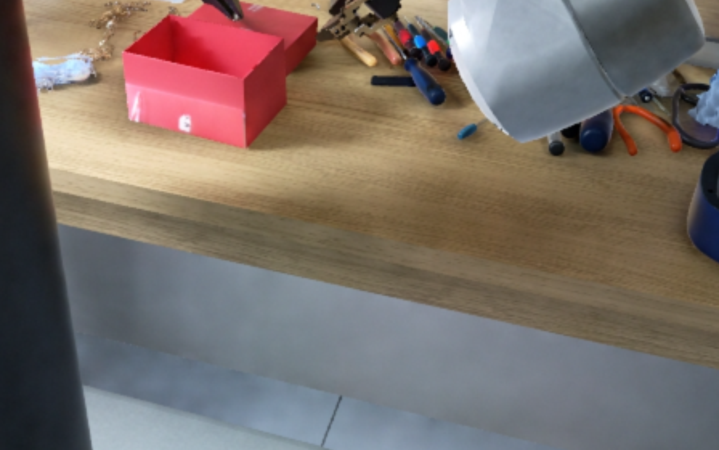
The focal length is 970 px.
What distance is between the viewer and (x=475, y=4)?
0.47 metres

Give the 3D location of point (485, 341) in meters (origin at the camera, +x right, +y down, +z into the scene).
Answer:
(0.199, 0.184, 1.541)

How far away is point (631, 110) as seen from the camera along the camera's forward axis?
1014mm

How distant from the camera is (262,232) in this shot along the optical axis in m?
0.86

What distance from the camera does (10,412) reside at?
83.2 centimetres

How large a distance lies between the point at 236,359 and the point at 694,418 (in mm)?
766

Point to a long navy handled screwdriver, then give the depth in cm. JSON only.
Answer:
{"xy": [426, 77], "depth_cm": 101.9}

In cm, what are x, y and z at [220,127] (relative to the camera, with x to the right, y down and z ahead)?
(-13.1, -9.2, 91.9)

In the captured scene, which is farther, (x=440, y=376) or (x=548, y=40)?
(x=440, y=376)

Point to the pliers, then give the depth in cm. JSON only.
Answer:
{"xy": [397, 58], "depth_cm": 107.4}

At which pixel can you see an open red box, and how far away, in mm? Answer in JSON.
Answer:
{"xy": [182, 79], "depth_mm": 901}

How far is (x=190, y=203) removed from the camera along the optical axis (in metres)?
0.86

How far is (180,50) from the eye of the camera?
39.36 inches

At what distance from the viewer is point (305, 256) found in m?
0.89

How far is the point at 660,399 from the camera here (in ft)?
4.97

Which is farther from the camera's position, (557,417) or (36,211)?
(557,417)

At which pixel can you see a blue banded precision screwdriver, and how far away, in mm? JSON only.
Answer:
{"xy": [422, 42], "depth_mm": 1104}

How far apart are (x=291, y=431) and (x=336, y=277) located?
2.591ft

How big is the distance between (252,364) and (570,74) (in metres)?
1.32

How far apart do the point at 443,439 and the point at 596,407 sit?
258 mm

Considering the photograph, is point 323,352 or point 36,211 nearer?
point 36,211
